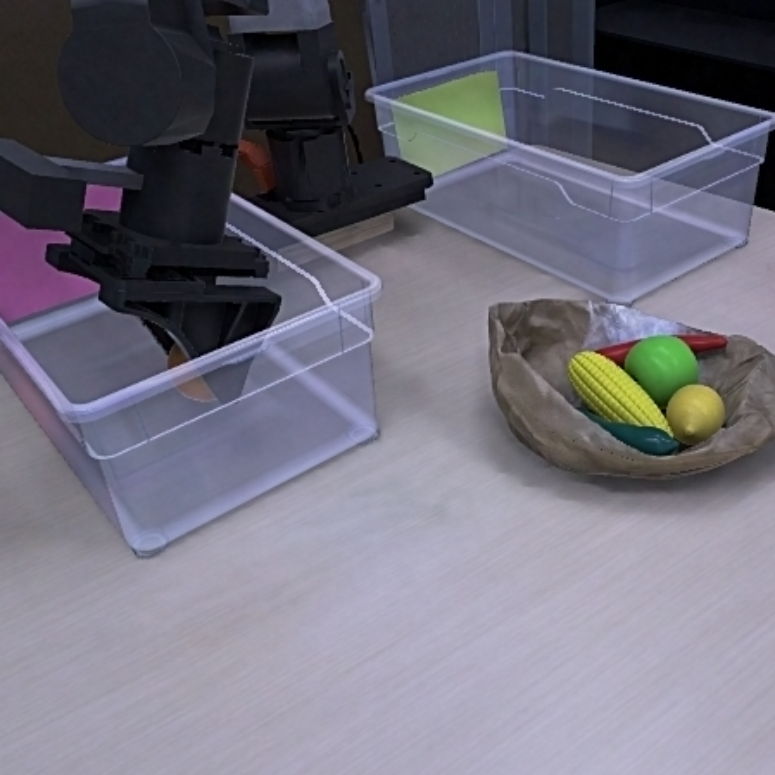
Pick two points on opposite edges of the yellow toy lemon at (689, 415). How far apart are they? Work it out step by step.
True size: about 3.2 cm
Endpoints: (666, 415), (724, 415)
Apparent size = 724 - 666 = 58 px
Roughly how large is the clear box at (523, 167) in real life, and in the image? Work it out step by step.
True size: about 33.0 cm
Endpoints: (381, 134), (750, 222)
Apparent size = sqrt((750 - 381)^2 + (222 - 134)^2) = 379 px
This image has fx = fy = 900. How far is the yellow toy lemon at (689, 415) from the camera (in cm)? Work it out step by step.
Distance from the camera = focal length * true size / apparent size = 900 * 3.2 / 58 = 49.7 cm
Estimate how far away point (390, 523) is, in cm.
49.0
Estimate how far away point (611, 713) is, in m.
0.385
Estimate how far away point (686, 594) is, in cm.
43.7
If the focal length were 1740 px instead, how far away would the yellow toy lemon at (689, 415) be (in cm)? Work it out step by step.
Distance from the camera = focal length * true size / apparent size = 1740 * 3.2 / 58 = 96.0 cm
